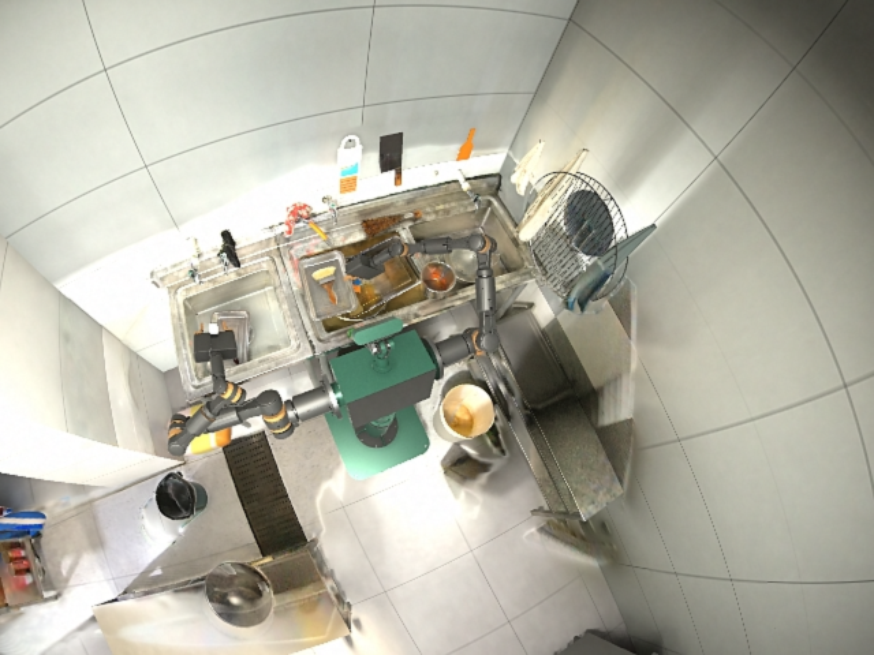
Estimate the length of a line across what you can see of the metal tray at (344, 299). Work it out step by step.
Physical size ≈ 20.5 cm
Edges: (303, 291), (350, 279)
Size in the image = √((350 - 303)² + (291 - 279)²) = 49 px
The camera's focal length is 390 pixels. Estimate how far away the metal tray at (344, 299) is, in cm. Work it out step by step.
Depth = focal length × physical size / size in the image = 390 × 20.5 / 49 = 163.2 cm
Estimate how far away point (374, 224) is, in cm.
179.3
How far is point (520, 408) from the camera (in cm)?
204.7
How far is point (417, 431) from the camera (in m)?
2.16
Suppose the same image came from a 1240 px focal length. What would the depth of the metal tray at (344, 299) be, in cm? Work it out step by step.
Depth = focal length × physical size / size in the image = 1240 × 20.5 / 49 = 518.8 cm
